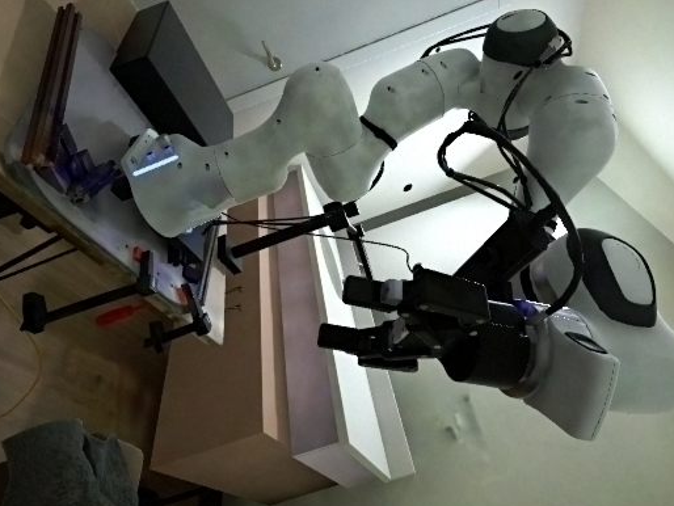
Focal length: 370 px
The estimated depth of the surface at (x=137, y=476) from the camera is 56.5 centimeters.
The z-distance from the camera to the surface at (x=345, y=16) is 158.4 centimeters.
Checking the surface at (x=317, y=355) against the surface at (x=554, y=274), the one with less depth is the surface at (x=554, y=274).
The z-distance from the camera to the surface at (x=660, y=83) is 148.0 centimeters.
The photo places the surface at (x=501, y=292) at a depth of 35.5 centimeters.
The surface at (x=194, y=113) sits 86.4 centimeters from the camera.
Measured in 3D, the distance from the surface at (x=345, y=16) to the surface at (x=554, y=274) is 162.9 centimeters.
